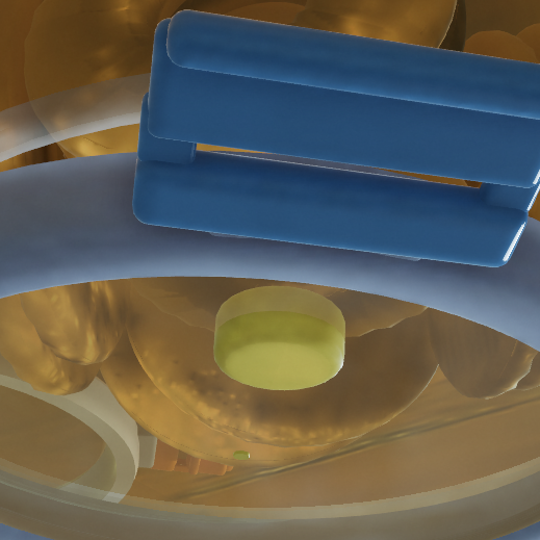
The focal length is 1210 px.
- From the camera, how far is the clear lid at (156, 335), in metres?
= 0.141
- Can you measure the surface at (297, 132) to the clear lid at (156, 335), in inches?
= 1.8
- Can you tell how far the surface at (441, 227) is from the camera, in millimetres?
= 110
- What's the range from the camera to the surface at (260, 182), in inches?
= 4.2
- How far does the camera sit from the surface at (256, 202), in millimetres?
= 109
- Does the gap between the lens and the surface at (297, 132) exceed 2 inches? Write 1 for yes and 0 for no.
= 1
